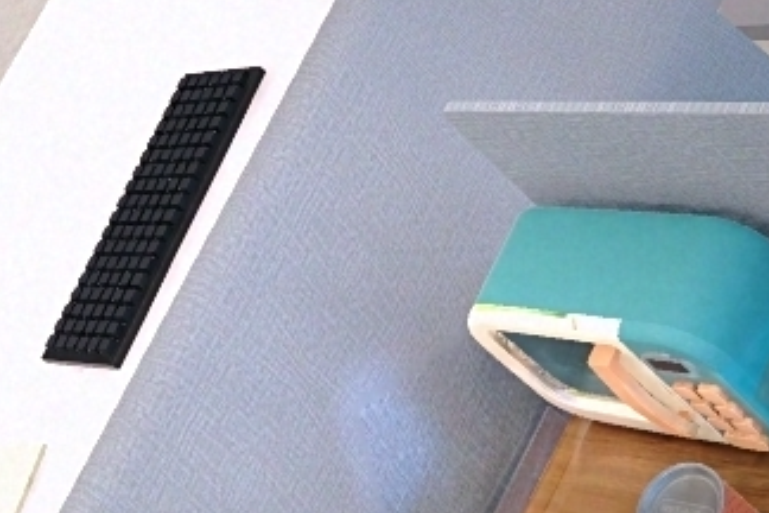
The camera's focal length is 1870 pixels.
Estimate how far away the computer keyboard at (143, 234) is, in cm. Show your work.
Physical size ≈ 35.7 cm
Edges: (78, 365), (226, 69)
Size in the image = √((226 − 78)² + (365 − 69)²) = 331 px
Depth = focal length × physical size / size in the image = 1870 × 35.7 / 331 = 201.7 cm
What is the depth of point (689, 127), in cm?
117.9
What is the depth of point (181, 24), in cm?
213.9
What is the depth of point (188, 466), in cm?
153.2
